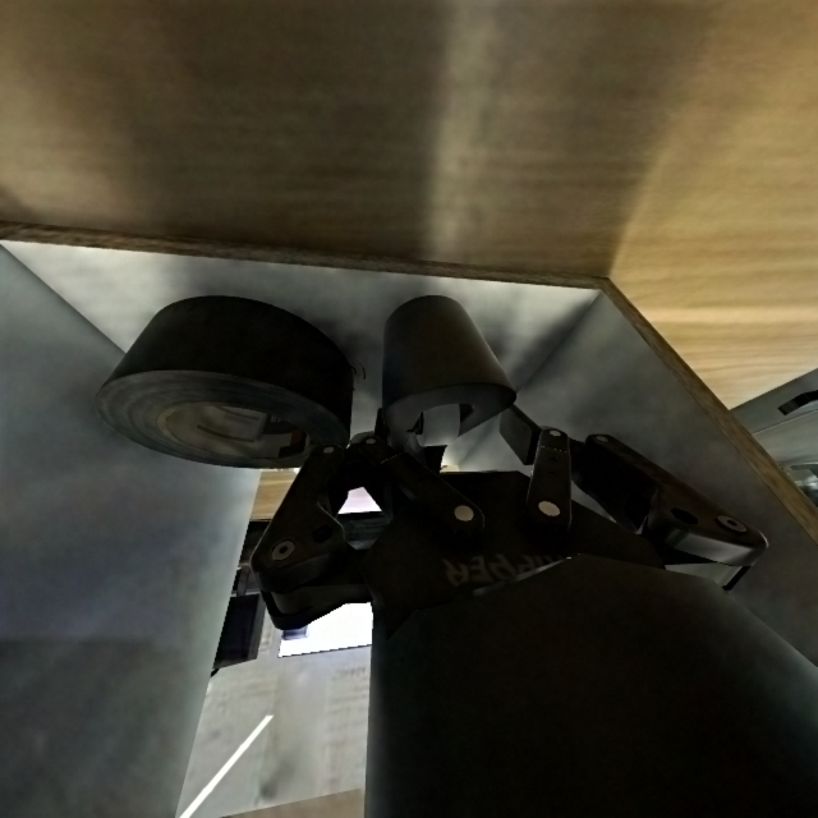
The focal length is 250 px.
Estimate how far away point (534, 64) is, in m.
0.09
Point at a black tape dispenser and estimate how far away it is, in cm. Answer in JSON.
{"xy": [421, 376], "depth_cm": 9.6}
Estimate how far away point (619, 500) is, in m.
0.10
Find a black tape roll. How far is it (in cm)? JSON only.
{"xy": [265, 404], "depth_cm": 12.5}
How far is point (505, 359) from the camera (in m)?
0.19
